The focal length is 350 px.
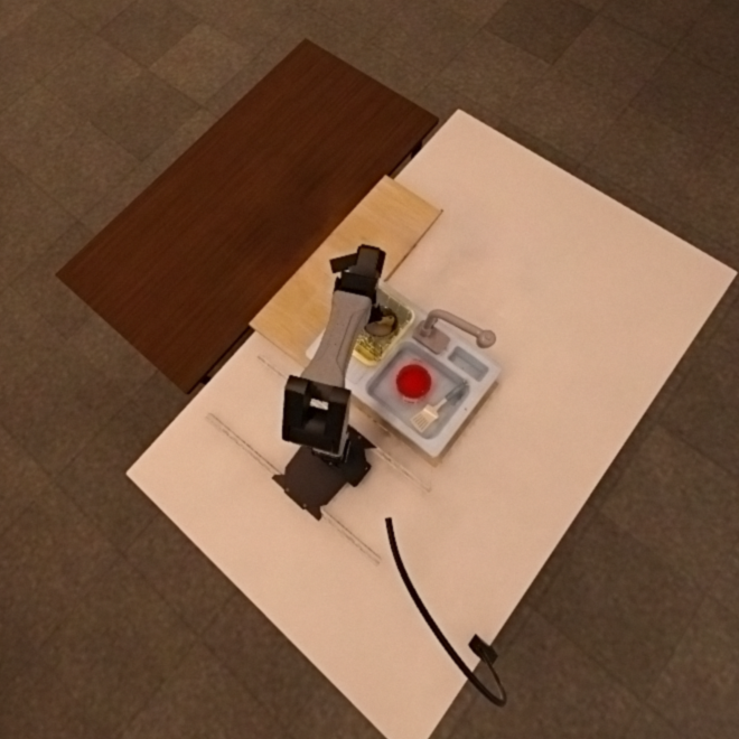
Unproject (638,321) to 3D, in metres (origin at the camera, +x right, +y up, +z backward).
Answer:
(0.739, 0.131, -1.005)

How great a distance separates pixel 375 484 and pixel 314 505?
164 millimetres

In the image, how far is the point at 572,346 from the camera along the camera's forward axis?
0.989 m

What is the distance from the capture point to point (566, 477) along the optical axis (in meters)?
0.910

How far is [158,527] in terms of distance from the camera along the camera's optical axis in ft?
5.095

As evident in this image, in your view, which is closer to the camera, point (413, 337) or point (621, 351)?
point (413, 337)

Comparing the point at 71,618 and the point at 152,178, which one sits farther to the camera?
the point at 152,178

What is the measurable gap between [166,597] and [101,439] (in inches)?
31.10

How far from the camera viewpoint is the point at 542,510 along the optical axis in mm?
892

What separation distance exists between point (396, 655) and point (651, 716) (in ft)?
4.505

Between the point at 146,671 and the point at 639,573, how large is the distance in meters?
2.114

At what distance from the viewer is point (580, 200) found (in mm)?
1093

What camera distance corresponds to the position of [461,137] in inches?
45.16

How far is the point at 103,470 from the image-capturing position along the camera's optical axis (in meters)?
1.608

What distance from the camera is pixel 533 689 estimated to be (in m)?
1.431

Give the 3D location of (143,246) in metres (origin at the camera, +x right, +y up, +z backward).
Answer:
(-0.714, 0.387, -1.077)

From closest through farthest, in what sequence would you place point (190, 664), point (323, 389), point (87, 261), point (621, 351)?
1. point (323, 389)
2. point (621, 351)
3. point (87, 261)
4. point (190, 664)
